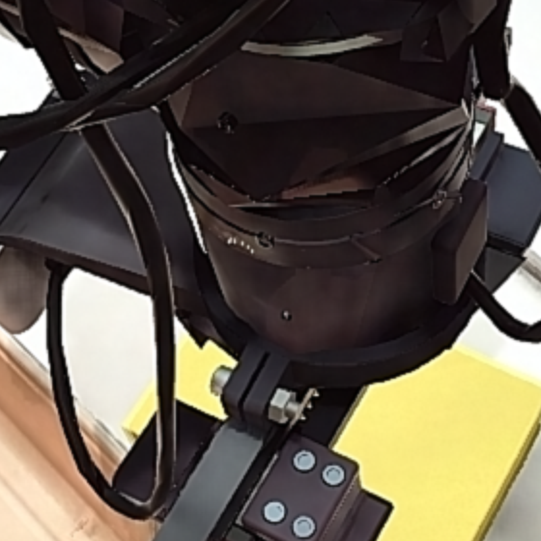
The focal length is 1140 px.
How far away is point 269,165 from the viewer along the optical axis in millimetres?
185

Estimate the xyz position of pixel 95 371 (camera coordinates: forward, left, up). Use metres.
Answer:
(0.407, 0.063, -0.037)

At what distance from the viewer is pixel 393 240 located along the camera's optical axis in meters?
0.202

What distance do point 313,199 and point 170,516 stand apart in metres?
0.082

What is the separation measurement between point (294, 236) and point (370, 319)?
36mm

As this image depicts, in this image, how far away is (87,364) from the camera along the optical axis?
40.9cm

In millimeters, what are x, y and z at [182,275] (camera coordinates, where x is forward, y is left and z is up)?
(249, 19, -1)

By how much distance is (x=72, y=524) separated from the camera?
376 millimetres

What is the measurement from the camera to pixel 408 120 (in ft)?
0.593

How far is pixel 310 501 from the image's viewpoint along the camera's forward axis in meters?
0.239

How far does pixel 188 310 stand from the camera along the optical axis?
10.04 inches

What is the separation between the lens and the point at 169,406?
20.7 centimetres

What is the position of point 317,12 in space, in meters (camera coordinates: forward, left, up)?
(0.161, -0.007, 0.036)

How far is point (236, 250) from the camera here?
216 millimetres
